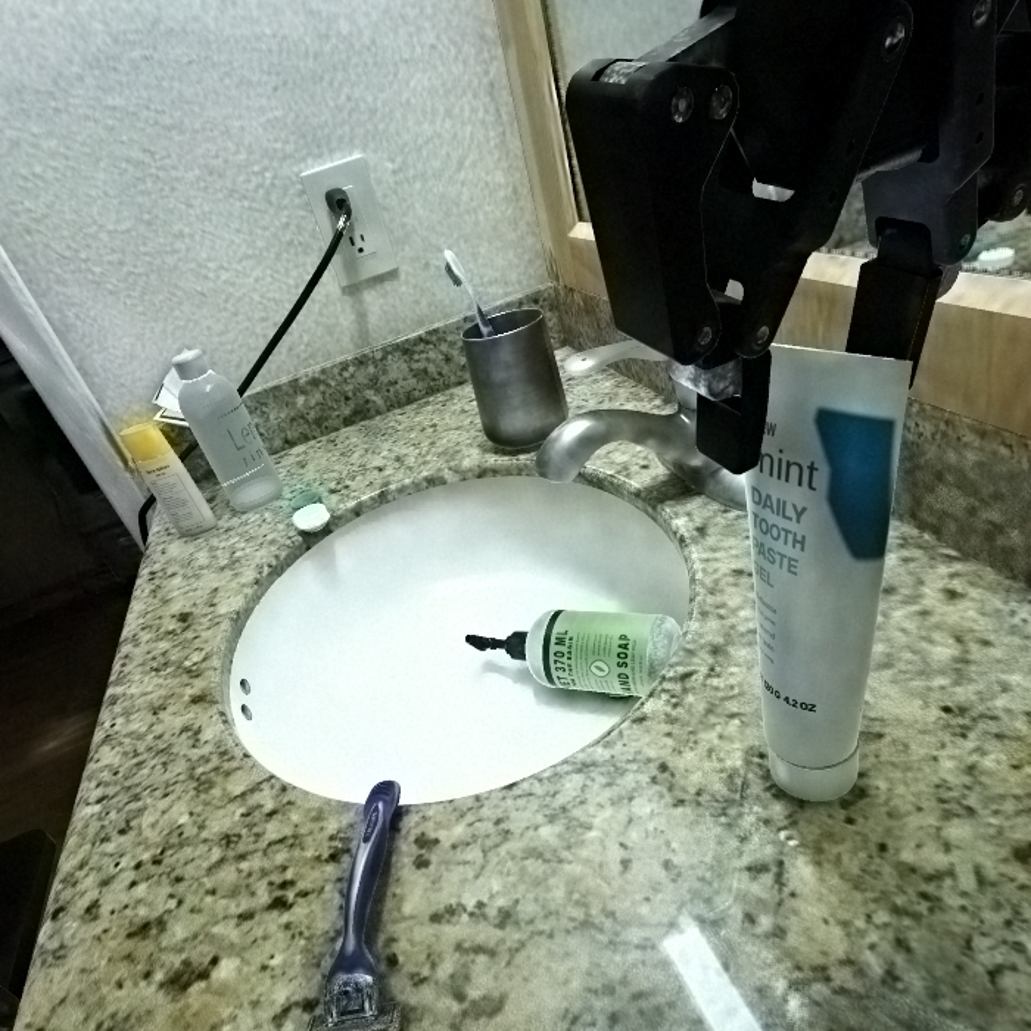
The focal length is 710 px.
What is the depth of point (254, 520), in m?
0.726
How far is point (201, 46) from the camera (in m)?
0.683
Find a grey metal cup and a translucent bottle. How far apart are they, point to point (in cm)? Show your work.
Grey metal cup: pixel (502, 368), depth ~ 63.7 cm
Translucent bottle: pixel (220, 404), depth ~ 68.3 cm
Gap in the image plane ~ 27.3 cm
Depth gap = 68.3 - 63.7 = 4.6 cm
Straight-line distance = sqrt(gap in the image plane**2 + depth gap**2) = sqrt(27.3**2 + 4.6**2) = 27.7 cm
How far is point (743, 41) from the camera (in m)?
0.136
